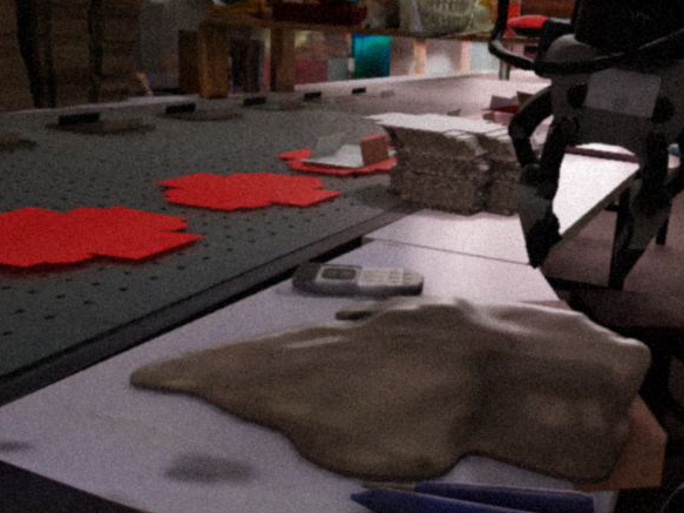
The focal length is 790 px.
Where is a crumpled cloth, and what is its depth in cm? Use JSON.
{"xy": [398, 424], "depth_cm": 38.0}
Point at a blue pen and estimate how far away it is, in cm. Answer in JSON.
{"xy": [404, 499], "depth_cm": 31.1}
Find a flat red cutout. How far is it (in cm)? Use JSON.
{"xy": [53, 240], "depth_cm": 65.4}
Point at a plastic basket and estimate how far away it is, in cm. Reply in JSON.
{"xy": [460, 22], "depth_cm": 159.7}
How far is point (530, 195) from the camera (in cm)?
41.3
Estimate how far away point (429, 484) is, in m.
0.327
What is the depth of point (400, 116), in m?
0.926
